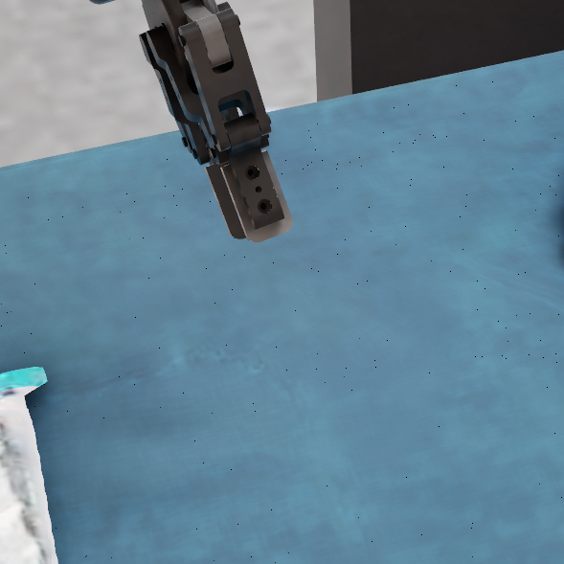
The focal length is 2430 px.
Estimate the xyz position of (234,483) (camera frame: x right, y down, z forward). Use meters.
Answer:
(-0.023, 0.095, 1.142)

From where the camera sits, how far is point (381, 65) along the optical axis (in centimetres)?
153.8

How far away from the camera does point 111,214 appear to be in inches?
51.24

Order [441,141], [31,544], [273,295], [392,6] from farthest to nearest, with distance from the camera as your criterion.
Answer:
[392,6], [441,141], [273,295], [31,544]

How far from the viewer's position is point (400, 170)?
4.332 feet

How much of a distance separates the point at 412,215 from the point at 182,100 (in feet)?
0.804

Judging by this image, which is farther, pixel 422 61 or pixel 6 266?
pixel 422 61

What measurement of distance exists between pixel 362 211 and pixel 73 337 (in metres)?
0.177

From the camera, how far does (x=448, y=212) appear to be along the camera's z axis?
4.237 ft

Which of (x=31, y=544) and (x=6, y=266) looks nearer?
(x=31, y=544)

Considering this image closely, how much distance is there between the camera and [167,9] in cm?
106.5

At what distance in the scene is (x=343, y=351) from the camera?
1.210 m

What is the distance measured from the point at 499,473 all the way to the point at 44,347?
0.796ft

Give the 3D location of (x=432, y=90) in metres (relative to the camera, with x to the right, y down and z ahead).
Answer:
(0.085, -0.109, 1.376)

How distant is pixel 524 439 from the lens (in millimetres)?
1157

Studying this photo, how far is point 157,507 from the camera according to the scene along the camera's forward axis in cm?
113.2

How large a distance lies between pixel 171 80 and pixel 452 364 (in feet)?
0.716

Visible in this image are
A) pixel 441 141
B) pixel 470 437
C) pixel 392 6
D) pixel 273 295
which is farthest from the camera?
pixel 392 6

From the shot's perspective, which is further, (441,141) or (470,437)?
(441,141)

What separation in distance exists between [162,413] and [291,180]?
19.2 centimetres

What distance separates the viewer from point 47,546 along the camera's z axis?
108.3 cm

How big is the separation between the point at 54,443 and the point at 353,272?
0.626 ft

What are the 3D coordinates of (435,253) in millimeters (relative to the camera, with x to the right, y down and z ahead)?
(80, -15, 1266)
